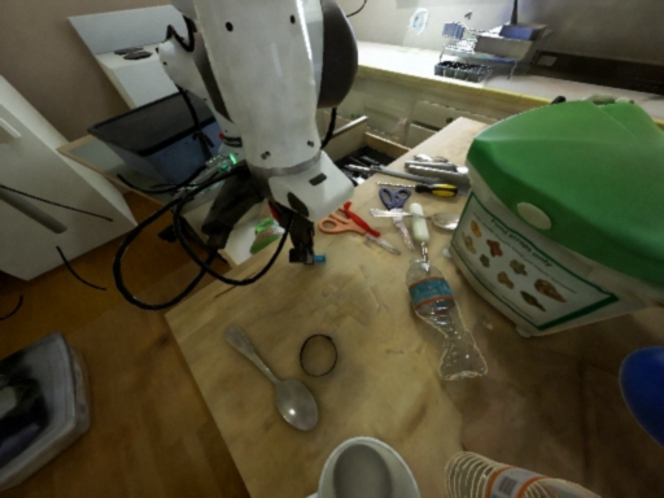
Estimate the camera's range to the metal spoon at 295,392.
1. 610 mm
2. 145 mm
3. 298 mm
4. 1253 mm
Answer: 3. 298 mm
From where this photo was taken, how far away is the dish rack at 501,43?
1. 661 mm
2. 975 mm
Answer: 2. 975 mm
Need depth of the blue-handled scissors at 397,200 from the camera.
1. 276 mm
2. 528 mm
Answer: 2. 528 mm
